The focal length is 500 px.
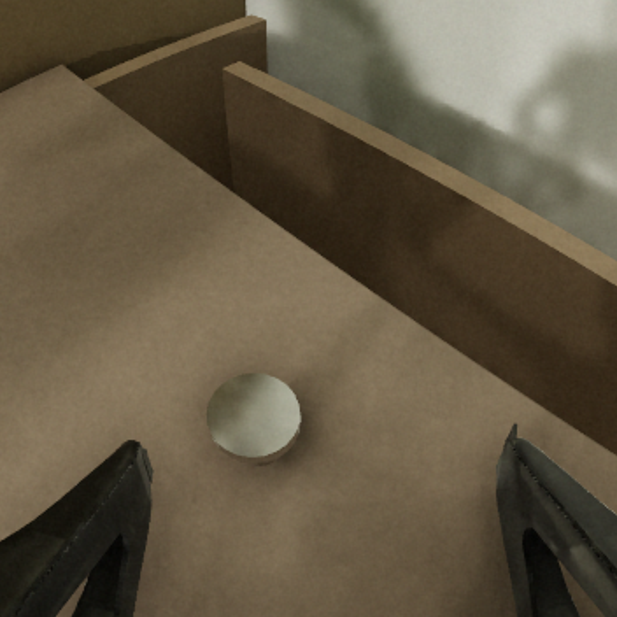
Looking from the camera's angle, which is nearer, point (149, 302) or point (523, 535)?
point (523, 535)

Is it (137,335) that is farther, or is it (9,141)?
(9,141)

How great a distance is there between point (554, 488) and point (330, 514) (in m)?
0.062

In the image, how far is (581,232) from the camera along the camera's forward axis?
0.902ft

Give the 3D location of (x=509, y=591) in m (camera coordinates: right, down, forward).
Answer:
(0.049, 0.075, 0.108)

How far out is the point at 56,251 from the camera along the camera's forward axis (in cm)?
17.4

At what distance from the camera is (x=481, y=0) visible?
224mm

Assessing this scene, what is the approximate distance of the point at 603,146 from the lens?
0.229 m

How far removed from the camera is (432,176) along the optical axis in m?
0.275

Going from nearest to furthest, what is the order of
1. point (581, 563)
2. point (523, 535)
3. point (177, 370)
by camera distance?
1. point (581, 563)
2. point (523, 535)
3. point (177, 370)

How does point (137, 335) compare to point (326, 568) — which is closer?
point (326, 568)

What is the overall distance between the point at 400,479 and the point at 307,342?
0.050 meters

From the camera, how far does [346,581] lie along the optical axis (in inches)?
4.42

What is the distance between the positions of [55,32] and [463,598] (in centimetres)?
34.9

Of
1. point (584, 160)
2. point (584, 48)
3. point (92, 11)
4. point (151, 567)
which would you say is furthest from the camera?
point (92, 11)

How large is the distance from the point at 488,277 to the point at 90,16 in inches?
12.13

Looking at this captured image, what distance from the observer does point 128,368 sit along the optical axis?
147 mm

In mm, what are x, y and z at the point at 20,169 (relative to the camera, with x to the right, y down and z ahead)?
(-138, -60, 203)

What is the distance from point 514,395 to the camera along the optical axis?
0.142 m

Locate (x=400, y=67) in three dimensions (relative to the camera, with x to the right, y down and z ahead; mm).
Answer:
(60, -155, 294)

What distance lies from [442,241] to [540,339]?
89 millimetres

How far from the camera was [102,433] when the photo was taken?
0.438ft

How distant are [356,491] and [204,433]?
4.4cm
